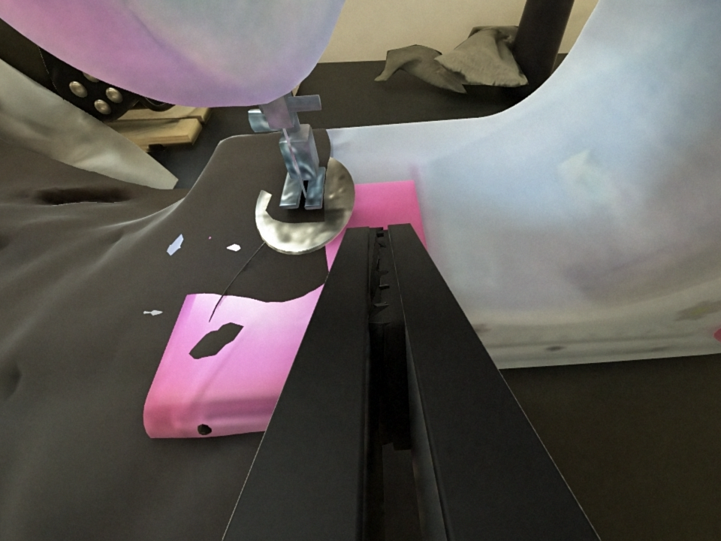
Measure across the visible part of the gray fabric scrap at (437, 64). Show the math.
Actual size ≈ 14.4 cm
Opposite edges: (380, 72), (512, 54)
Size in the image = sqrt((512 - 380)^2 + (72 - 54)^2) = 133 px
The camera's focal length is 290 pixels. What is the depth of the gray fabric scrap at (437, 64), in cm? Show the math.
Distance = focal length * actual size / size in the image = 290 * 14.4 / 133 = 31.4 cm
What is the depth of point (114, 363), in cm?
9.3
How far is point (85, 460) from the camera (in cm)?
8.0
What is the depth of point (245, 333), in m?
0.091
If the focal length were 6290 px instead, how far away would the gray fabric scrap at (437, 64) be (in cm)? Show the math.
Distance = focal length * actual size / size in the image = 6290 * 14.4 / 133 = 681.0 cm
